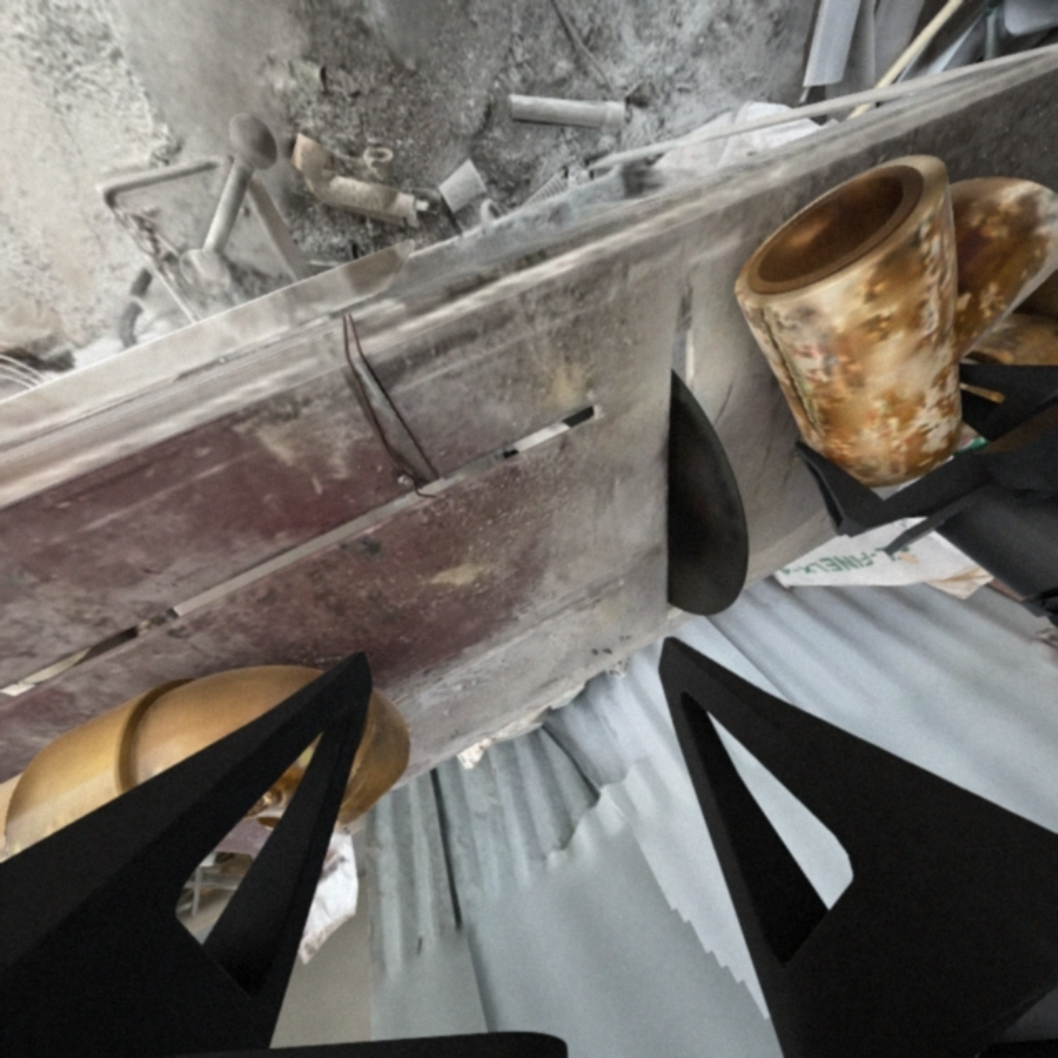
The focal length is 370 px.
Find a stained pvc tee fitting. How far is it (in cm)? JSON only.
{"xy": [890, 332], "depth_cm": 18.4}
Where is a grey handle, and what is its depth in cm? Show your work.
Pixel: (193, 265)
Edges: (199, 290), (261, 121)
Size in the image = √((261 - 199)² + (290 - 121)²) = 180 px
Actual size ≈ 10.4 cm
Depth = focal length · actual size / size in the image = 370 · 10.4 / 180 = 21.4 cm
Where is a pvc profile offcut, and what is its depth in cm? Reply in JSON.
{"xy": [841, 32], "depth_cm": 67.7}
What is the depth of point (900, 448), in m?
0.239
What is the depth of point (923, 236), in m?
0.158
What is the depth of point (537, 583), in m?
0.327
